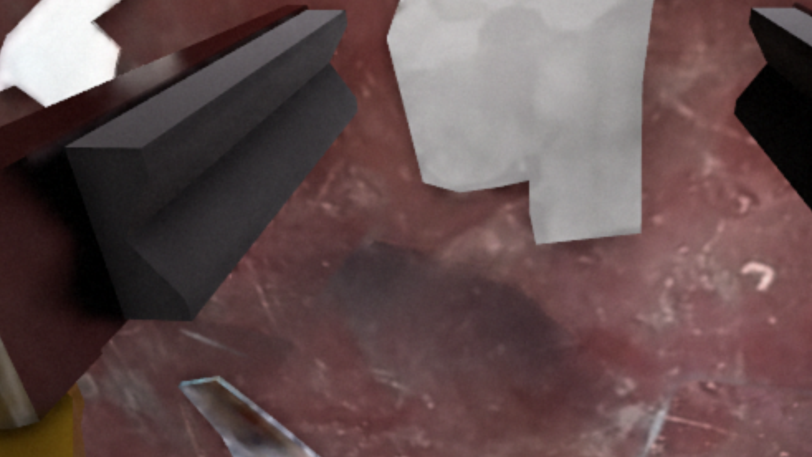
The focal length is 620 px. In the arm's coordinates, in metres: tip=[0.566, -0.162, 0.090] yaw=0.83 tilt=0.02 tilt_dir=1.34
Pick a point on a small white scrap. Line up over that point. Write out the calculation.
Small white scrap: at (63, 30)
Where the gripper would land: (542, 39)
Error right in the image ≈ -0.109 m
Error up in the image ≈ 0.002 m
Image right, in the arm's axes = (cos(yaw), sin(yaw)) = (cos(0.83), sin(0.83)) = (0.675, 0.738)
Image up, in the arm's axes = (-sin(yaw), cos(yaw)) = (-0.738, 0.675)
Move = error right × image right + error up × image up = -0.109 × (0.675, 0.738) + 0.002 × (-0.738, 0.675) = (-0.075, -0.079) m
New position = tip + move = (0.566, -0.162) + (-0.075, -0.079) = (0.491, -0.241) m
Length of the move = √((-0.075)² + (-0.079)²) = 0.109 m
Lined up before the move (within 0.02 m)? 0.109 ≥ 0.02, so no
